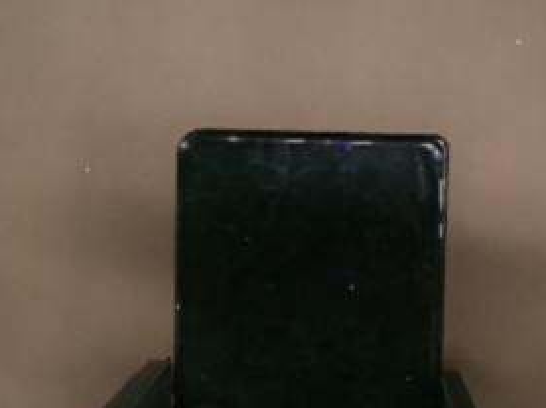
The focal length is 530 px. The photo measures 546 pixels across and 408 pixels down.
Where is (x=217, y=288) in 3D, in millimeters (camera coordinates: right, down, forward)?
(-13, 22, 143)

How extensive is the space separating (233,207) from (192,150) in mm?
18

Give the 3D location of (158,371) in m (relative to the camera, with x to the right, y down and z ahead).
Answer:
(-0.028, 0.043, 0.144)

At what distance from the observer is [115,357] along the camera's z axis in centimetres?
20.6

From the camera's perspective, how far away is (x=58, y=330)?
20.8cm

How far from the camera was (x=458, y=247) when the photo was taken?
0.180 meters

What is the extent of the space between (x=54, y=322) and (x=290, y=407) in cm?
10.6

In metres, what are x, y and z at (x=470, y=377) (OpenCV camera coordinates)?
(0.071, 0.063, 0.185)

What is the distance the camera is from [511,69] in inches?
6.69

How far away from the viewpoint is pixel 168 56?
7.47 inches

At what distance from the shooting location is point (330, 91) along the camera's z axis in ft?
0.596

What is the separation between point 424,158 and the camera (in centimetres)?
12.9

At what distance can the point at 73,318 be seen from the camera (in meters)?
0.207

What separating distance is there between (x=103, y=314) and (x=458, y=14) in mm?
165

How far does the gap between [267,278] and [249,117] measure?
0.069 meters

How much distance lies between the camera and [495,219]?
0.177 metres
